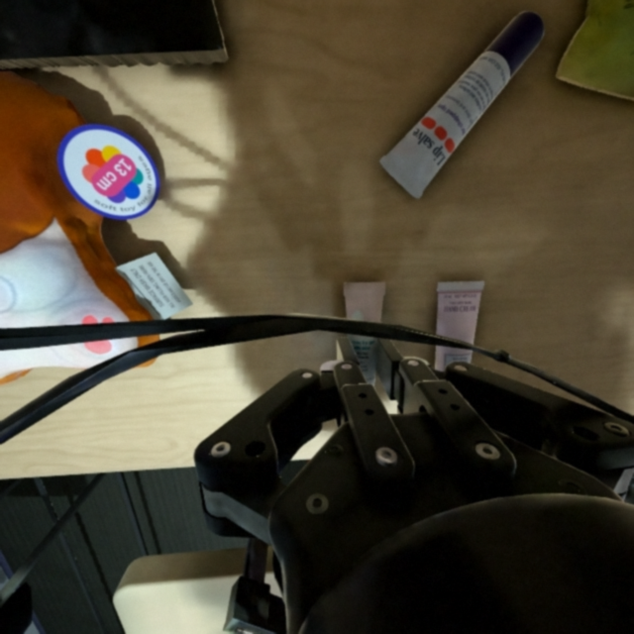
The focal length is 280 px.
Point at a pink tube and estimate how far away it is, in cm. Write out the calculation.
Pixel: (450, 303)
Edges: (438, 305), (478, 313)
Size in the image = √((478 − 438)² + (313 − 305)²) = 41 px
Real size ≈ 2.6 cm
Distance from the camera = focal length × real size / size in the image = 280 × 2.6 / 41 = 17.8 cm
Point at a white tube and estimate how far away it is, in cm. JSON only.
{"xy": [433, 132], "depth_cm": 13.6}
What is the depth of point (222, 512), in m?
0.078
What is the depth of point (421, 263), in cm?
16.8
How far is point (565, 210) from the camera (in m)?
0.163
